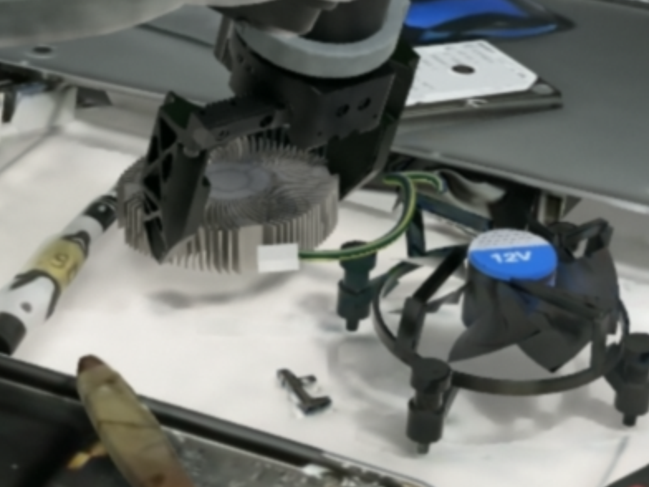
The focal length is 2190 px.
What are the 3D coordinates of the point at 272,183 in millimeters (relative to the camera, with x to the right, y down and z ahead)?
(-21, -24, 877)

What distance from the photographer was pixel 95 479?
744 millimetres

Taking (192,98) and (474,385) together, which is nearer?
(474,385)

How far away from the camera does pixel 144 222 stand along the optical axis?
0.839 m

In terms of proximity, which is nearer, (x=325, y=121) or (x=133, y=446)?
(x=133, y=446)

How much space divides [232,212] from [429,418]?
5.12 inches

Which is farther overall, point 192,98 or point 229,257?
point 192,98

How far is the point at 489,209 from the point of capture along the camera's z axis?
91.4cm

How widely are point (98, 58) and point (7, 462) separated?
0.892 feet

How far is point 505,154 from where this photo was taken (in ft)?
2.984

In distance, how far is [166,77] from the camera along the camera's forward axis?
3.140ft

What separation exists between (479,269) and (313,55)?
3.92 inches

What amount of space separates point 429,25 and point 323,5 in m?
0.433

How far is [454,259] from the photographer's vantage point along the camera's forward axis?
2.624 feet

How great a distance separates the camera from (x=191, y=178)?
2.639ft

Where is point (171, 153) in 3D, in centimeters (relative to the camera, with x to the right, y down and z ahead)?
(-5.6, -3.3, 79.6)

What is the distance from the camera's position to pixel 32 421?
2.525 ft
